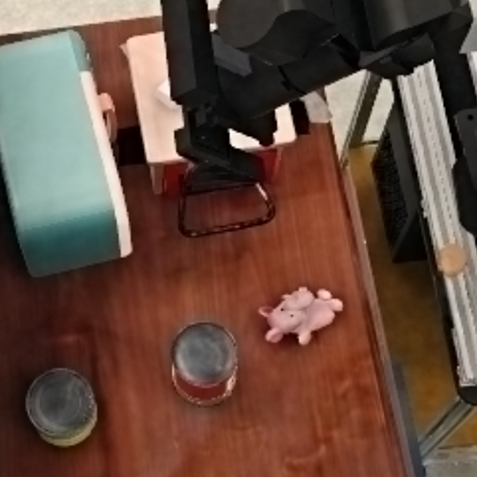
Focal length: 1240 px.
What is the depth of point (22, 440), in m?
1.22
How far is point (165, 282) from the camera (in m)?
1.28
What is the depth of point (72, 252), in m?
1.21
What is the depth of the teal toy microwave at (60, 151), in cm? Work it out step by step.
Physical span: about 23.2 cm
Edges: (35, 37), (85, 264)
Apparent span = sqrt((85 - 35)^2 + (264 - 37)^2) = 232 px
Depth = focal length * physical span / apparent span = 1240 * 23.2 / 232 = 124.0 cm
